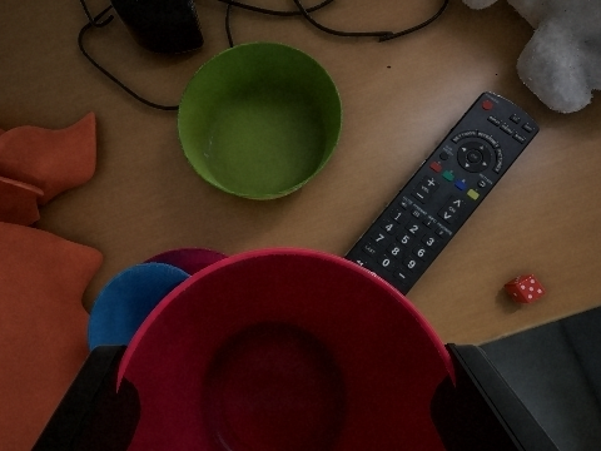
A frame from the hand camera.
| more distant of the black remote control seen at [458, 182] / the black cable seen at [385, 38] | the black cable |
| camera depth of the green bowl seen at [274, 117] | 30.5 cm |
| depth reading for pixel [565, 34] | 27.9 cm |
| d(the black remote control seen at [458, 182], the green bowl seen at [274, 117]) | 15.2 cm |
